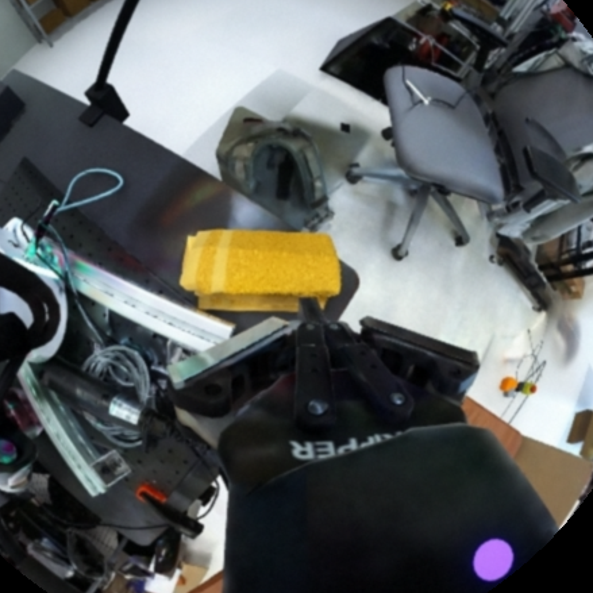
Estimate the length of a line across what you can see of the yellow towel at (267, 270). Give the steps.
Physical span ≈ 17.0 cm
Edge pixels: (182, 269), (340, 272)
Span in pixels = √((340 - 182)² + (272 - 269)²) = 158 px
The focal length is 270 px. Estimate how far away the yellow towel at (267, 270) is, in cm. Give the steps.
Distance = focal length × physical span / span in pixels = 270 × 17.0 / 158 = 29.1 cm
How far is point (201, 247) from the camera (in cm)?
29.0
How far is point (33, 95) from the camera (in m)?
0.417
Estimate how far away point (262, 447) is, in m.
0.061
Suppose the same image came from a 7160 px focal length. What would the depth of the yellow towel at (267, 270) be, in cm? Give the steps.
Distance = focal length × physical span / span in pixels = 7160 × 17.0 / 158 = 770.4 cm
